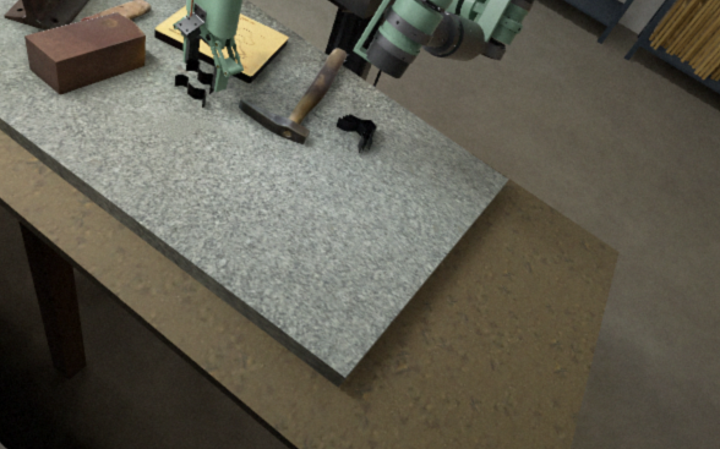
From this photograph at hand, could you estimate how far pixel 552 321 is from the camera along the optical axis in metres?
0.954

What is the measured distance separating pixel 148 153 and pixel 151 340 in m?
0.944

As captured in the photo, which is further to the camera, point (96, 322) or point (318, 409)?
point (96, 322)

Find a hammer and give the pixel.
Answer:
(263,118)

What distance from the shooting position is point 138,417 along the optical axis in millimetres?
1519

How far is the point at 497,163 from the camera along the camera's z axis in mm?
2667

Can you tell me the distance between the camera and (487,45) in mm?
1097

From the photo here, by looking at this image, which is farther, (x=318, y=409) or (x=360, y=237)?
(x=360, y=237)

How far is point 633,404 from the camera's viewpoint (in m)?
2.035

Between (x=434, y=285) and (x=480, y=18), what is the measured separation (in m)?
0.529

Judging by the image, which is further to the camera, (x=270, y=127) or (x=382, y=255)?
(x=270, y=127)

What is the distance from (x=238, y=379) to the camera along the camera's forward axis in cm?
73.3

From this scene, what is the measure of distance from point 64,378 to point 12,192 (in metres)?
0.907

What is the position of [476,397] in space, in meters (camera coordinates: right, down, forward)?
(0.169, 0.249, 0.822)

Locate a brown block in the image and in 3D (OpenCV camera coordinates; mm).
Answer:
(108, 45), at (-403, -287, 898)

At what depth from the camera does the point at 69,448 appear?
1.427m

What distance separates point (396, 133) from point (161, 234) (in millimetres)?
491

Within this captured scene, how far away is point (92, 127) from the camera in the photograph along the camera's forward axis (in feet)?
2.858

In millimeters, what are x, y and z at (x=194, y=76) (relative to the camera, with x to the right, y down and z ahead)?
(-299, -268, 1012)
